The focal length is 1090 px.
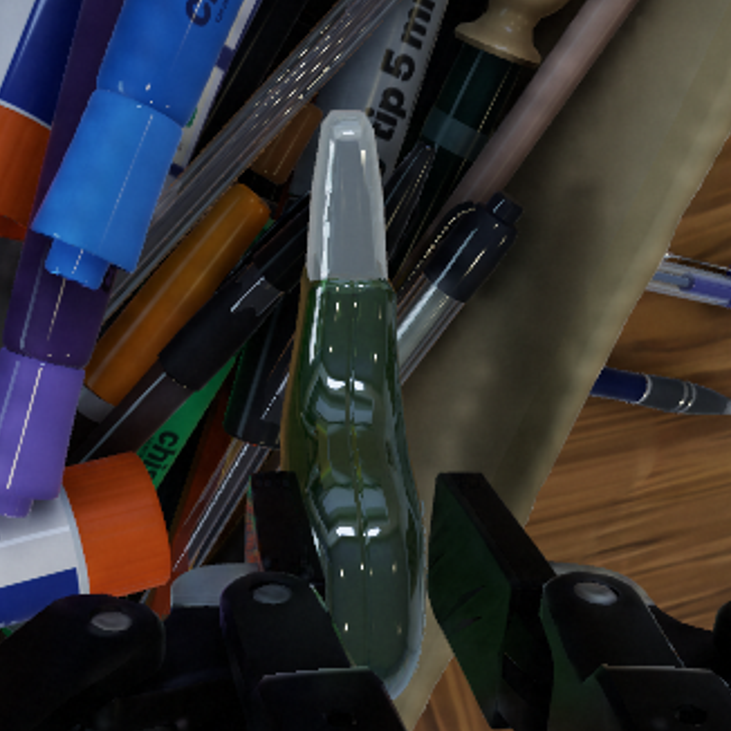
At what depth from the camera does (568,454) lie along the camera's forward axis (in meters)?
0.366

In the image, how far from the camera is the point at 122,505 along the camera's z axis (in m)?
0.193

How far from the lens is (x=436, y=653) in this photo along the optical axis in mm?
212

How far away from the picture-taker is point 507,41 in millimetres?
211

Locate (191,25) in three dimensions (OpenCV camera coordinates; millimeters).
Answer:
(-26, -49, 159)

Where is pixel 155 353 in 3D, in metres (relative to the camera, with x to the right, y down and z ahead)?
(-0.040, -0.002, 0.205)

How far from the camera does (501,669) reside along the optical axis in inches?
5.40

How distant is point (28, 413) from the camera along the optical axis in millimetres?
174

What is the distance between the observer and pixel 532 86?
20.8 centimetres

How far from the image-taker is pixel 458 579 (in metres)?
0.152

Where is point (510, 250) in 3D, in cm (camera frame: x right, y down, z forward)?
(2.7, -2.2, 21.9)

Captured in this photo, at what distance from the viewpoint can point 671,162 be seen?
0.193 meters
